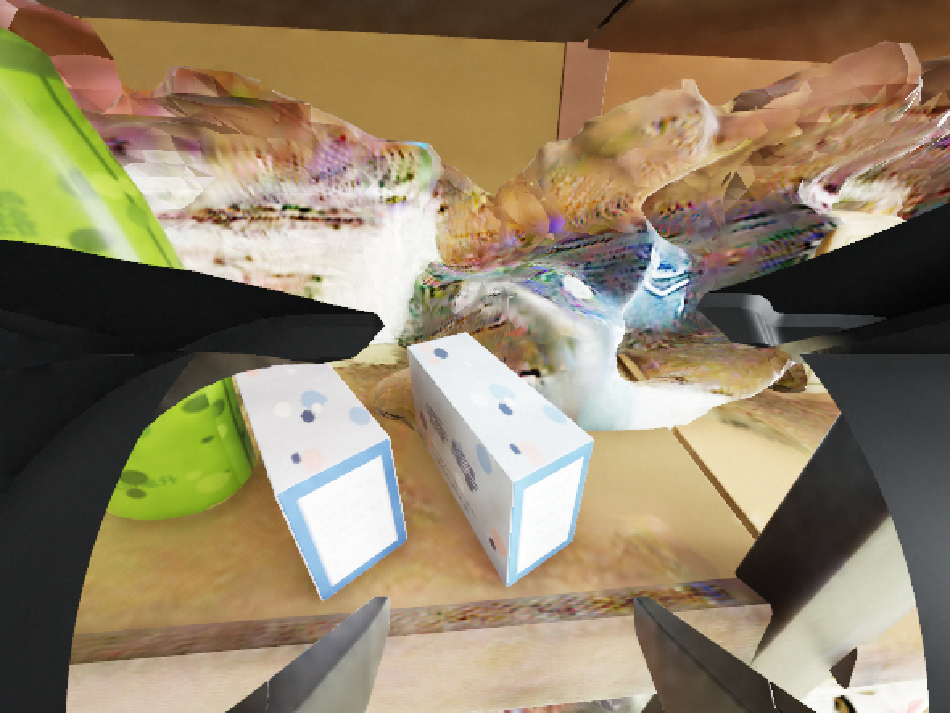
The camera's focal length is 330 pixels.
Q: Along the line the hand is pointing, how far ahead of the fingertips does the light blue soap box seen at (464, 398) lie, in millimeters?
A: around 36 mm
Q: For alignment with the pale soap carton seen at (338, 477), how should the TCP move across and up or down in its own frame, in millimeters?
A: left: 56 mm, up: 36 mm
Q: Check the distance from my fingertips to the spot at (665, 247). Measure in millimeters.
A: around 243 mm
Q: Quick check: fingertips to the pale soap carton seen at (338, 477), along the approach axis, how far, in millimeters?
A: around 9 mm
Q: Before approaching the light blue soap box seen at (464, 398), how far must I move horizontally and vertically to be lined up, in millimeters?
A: left: 18 mm, up: 59 mm
